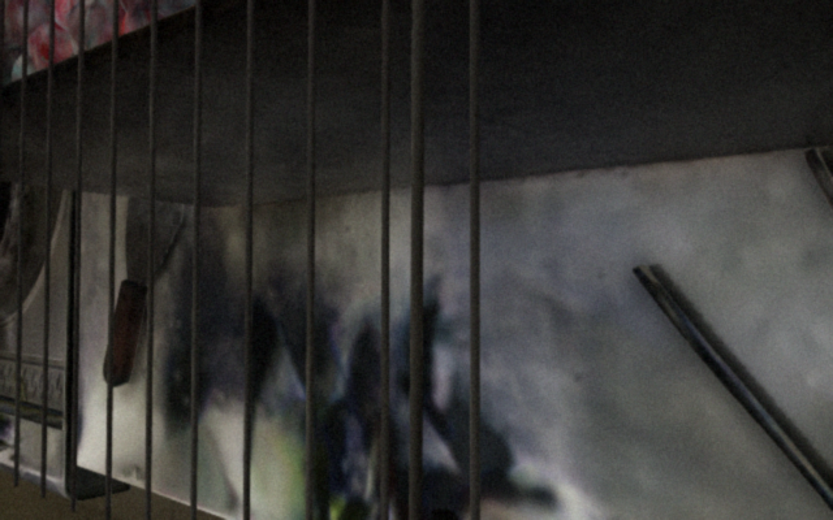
In which lateral direction, left or right, does the thin dark rod at <77, 293> sit relative to the gripper?
(1) left
(2) right
=> 1
Distance the end effector must still advance to come level with the thin dark rod at <77, 293>?
(1) 13 cm
(2) 2 cm
(3) 7 cm
(4) 4 cm
=> 1
